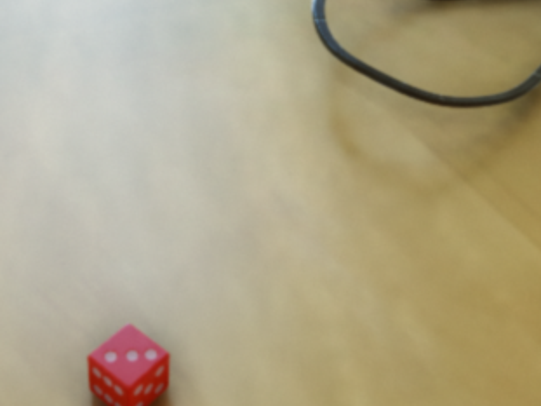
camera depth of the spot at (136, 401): 22.1 centimetres
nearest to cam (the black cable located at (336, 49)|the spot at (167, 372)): the spot at (167, 372)
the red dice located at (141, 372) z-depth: 21.9 centimetres
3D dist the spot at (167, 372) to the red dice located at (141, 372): 1.1 centimetres
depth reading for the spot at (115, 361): 22.0 centimetres
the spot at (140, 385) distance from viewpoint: 21.9 centimetres
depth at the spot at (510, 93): 32.6 centimetres
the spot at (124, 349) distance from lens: 22.3 centimetres
